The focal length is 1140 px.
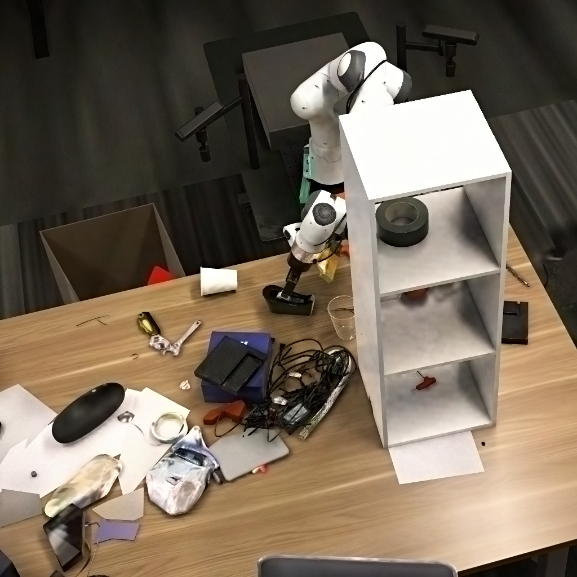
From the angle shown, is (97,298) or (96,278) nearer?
(97,298)

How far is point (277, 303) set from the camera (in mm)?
3397

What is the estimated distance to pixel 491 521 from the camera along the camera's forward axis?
113.55 inches

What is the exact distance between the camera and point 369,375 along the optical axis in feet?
9.964

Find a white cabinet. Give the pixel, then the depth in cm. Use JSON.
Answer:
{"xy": [451, 149], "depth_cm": 249.0}

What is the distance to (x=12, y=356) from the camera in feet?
11.228

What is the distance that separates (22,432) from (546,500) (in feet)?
4.760

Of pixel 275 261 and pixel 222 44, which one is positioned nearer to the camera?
pixel 275 261

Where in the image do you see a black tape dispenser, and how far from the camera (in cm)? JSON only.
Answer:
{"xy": [297, 305], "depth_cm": 339.0}

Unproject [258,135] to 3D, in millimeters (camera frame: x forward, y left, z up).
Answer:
(3983, 105, 535)

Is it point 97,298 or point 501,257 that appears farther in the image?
point 97,298

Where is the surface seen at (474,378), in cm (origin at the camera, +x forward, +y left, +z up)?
(317.9, -52.0, -25.2)

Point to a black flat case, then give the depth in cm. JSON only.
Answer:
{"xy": [238, 362], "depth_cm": 318.9}

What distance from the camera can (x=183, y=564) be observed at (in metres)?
2.883

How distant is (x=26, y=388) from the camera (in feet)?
10.933

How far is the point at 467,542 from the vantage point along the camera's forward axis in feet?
9.351

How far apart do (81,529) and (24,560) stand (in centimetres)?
16.6

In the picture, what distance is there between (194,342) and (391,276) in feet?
3.027

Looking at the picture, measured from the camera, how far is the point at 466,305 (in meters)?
2.969

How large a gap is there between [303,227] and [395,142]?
0.668 meters

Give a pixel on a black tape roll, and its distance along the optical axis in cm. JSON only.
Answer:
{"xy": [393, 212], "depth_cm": 276.4}
